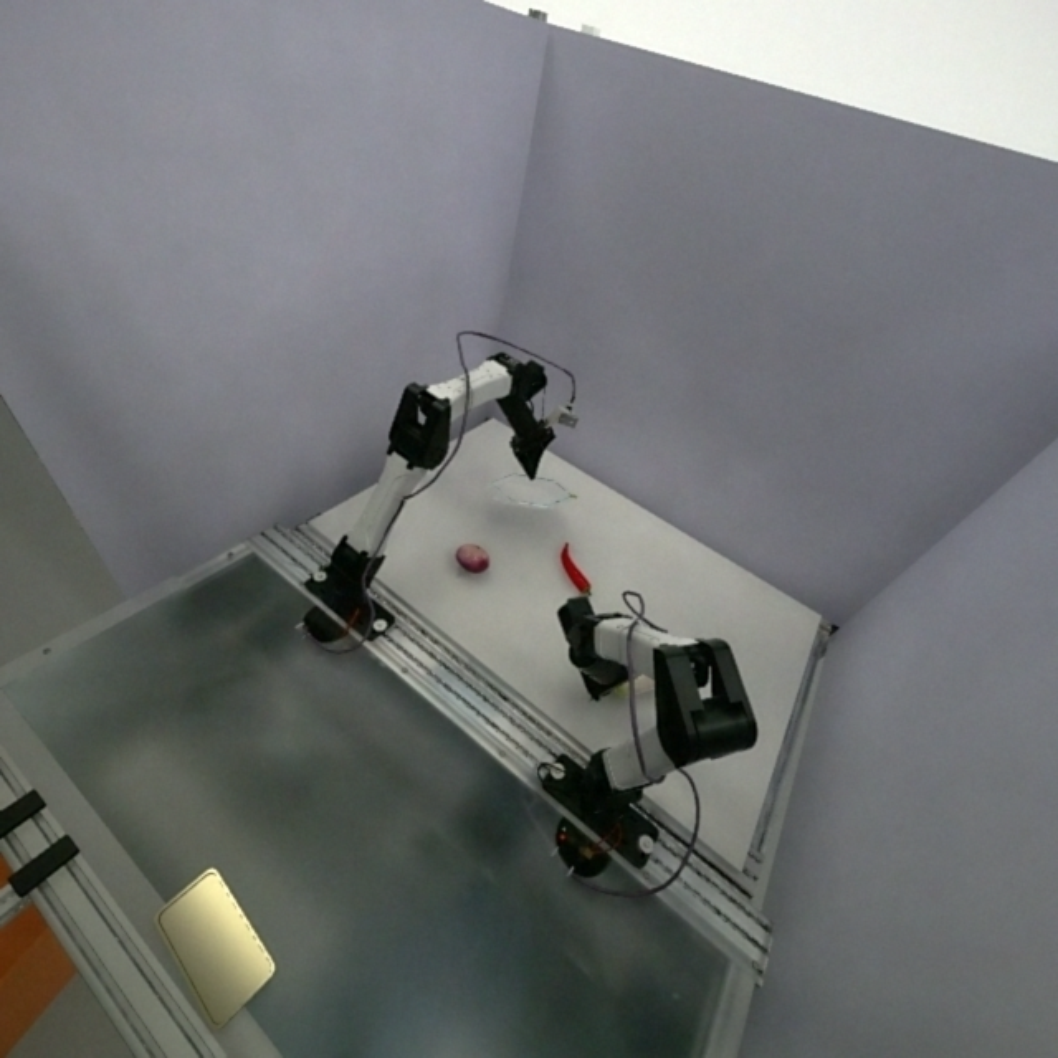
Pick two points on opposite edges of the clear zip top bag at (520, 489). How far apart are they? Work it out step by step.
Actual size: about 22.5 cm
Edges: (487, 484), (574, 499)
Apparent size = sqrt((574 - 487)^2 + (499 - 484)^2) = 88 px
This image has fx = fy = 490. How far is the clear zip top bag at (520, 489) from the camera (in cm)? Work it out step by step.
Depth = focal length * actual size / apparent size = 490 * 22.5 / 88 = 125.3 cm
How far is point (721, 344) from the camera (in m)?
1.115
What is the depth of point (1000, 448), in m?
0.925
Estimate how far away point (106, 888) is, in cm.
64.6
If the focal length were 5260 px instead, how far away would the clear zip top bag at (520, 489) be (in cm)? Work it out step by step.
Depth = focal length * actual size / apparent size = 5260 * 22.5 / 88 = 1344.9 cm
